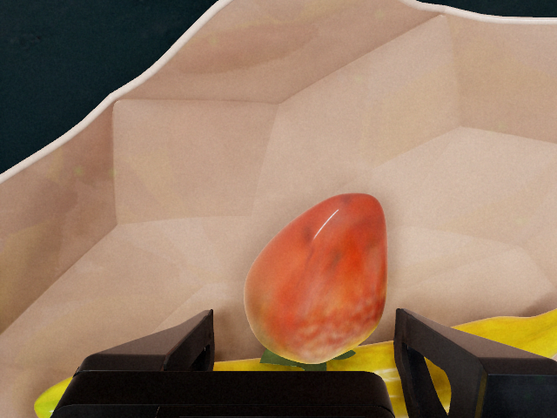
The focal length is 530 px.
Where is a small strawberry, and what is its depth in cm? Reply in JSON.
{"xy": [313, 256], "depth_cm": 17.3}
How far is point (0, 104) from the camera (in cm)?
17.4
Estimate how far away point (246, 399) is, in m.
0.109
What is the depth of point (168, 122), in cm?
14.6
